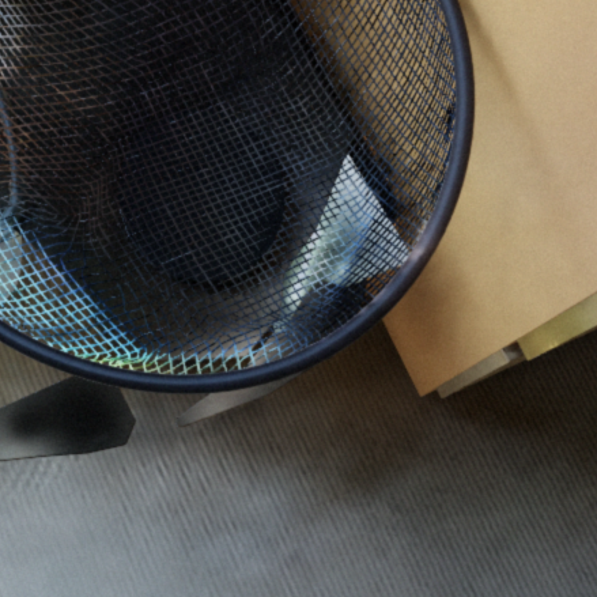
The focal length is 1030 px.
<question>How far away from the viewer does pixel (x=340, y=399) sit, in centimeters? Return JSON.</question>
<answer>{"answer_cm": 103.2}</answer>
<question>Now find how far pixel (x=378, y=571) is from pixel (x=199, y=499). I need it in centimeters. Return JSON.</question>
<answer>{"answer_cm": 18.2}</answer>
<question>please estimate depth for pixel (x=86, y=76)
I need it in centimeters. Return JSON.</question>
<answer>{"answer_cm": 77.3}</answer>
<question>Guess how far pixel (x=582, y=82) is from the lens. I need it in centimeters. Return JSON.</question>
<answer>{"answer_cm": 54.7}</answer>
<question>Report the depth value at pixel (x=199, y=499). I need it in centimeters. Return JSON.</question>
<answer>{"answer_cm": 99.1}</answer>
